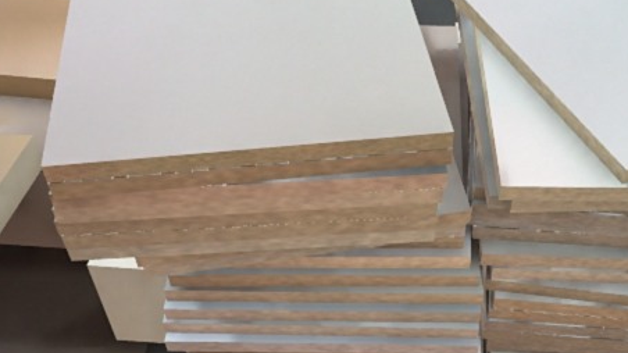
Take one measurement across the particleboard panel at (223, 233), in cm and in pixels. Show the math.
Physical size ≈ 23.6 cm
Edges: (64, 243), (437, 221)
Size in pixels = √((437 − 64)² + (243 − 221)²) = 374 px
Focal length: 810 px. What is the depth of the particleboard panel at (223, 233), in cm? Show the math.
Depth = focal length × physical size ÷ size in pixels = 810 × 23.6 ÷ 374 = 51.1 cm
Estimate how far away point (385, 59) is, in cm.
53.3
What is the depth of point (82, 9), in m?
0.555
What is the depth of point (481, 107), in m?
0.609
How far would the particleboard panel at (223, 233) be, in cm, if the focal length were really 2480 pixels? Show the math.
Depth = focal length × physical size ÷ size in pixels = 2480 × 23.6 ÷ 374 = 156.5 cm
